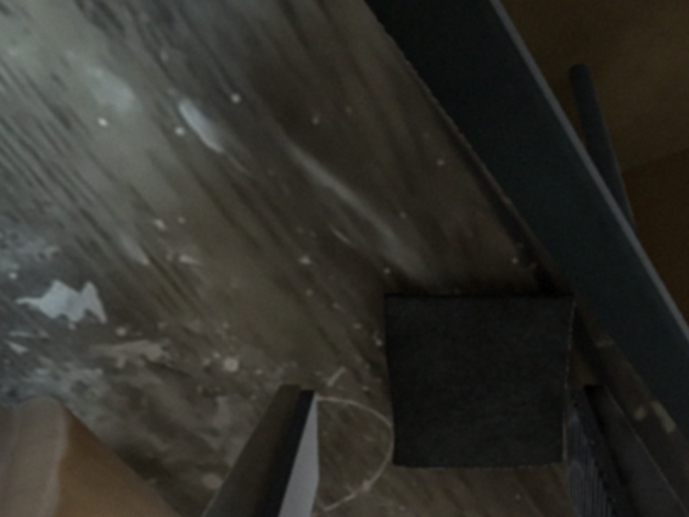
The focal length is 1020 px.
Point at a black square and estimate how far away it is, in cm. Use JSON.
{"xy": [452, 363], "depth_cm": 20.9}
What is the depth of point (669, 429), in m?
0.225
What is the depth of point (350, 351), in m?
0.213
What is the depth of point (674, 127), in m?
1.008
